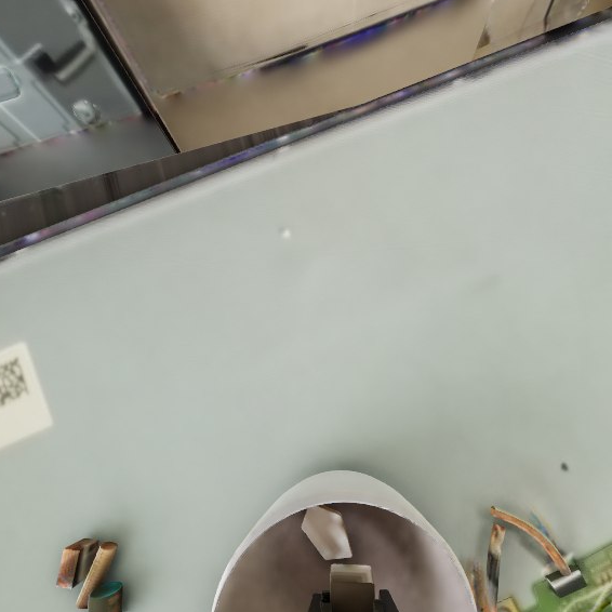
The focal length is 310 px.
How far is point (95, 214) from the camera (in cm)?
17.9
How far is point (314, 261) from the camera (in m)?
0.17
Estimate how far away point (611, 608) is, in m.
0.14
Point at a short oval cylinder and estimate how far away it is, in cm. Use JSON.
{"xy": [110, 608], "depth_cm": 13.4}
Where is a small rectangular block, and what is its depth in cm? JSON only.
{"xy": [85, 553], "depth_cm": 13.9}
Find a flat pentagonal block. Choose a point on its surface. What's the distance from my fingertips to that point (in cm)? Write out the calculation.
Where the fingertips would meet: pixel (351, 608), depth ≈ 9.0 cm
Flat pentagonal block: pixel (320, 527), depth ≈ 13.3 cm
Ahead = object depth − fingertip depth = 13.3 − 9.0 = 4.3 cm
Right of the fingertips ≈ -1.1 cm
Down from the fingertips ≈ 0.1 cm
Distance = √(ahead² + right² + down²) = √(4.3² + (-1.1)² + 0.1²) = 4.4 cm
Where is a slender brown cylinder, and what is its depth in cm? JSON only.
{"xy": [97, 580], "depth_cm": 13.9}
